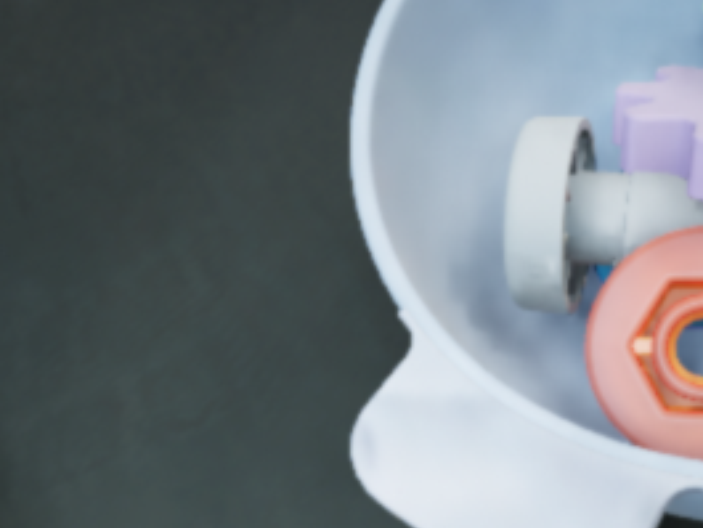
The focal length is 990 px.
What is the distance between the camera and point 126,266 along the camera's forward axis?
0.223 m

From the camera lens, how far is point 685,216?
0.498 feet

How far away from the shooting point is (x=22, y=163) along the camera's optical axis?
0.248 m

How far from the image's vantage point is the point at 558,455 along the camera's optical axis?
0.115 meters

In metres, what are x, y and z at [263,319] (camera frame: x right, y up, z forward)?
(-0.017, -0.012, 0.205)

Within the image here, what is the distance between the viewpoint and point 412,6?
0.529 feet

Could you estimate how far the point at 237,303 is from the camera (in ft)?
0.685

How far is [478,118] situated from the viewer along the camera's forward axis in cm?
18.2

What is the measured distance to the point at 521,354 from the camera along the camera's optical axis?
6.57 inches

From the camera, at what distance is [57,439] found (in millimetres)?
207
